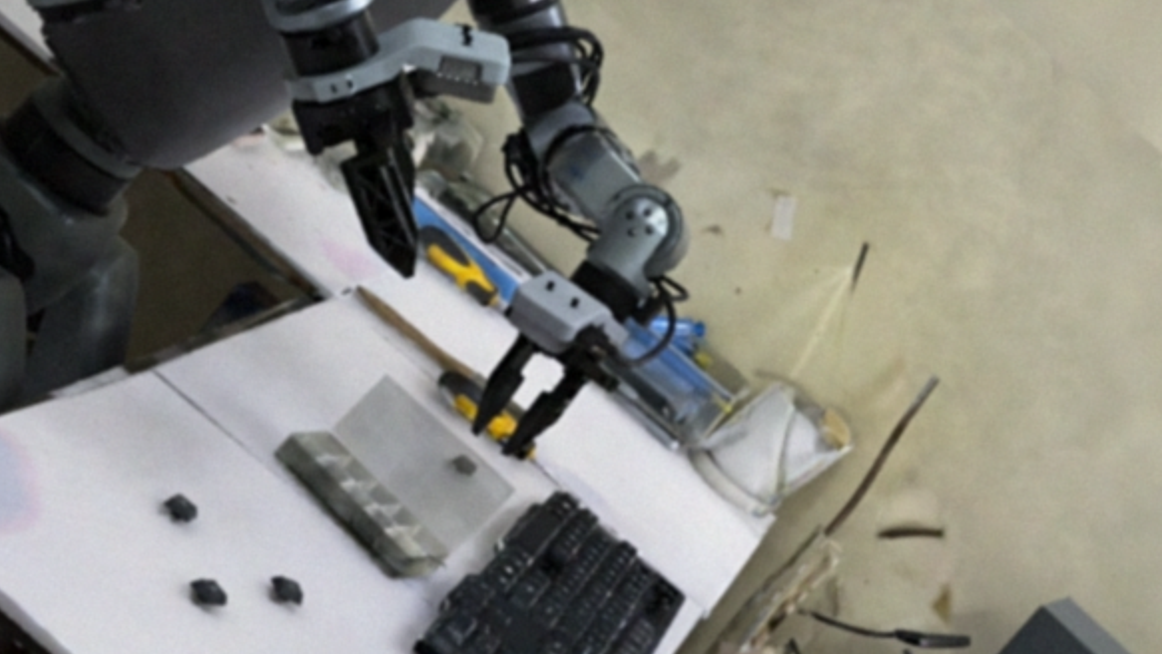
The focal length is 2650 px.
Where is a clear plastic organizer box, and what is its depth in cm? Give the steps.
Pixel: (433, 475)
Edges: (340, 420), (463, 544)
Size in pixels = sqrt((463 - 340)^2 + (544 - 420)^2) = 175 px
Actual size ≈ 12.4 cm
Depth = focal length * actual size / size in pixels = 2650 * 12.4 / 175 = 187.8 cm
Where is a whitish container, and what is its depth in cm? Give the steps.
Pixel: (756, 463)
Edges: (738, 412), (799, 488)
Size in pixels = sqrt((799 - 738)^2 + (488 - 412)^2) = 97 px
Actual size ≈ 9.0 cm
Depth = focal length * actual size / size in pixels = 2650 * 9.0 / 97 = 245.9 cm
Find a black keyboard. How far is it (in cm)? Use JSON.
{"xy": [557, 609], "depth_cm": 186.4}
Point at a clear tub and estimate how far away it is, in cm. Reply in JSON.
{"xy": [674, 377], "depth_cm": 243.6}
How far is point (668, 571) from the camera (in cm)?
217.4
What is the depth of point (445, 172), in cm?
254.5
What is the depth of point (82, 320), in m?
1.891
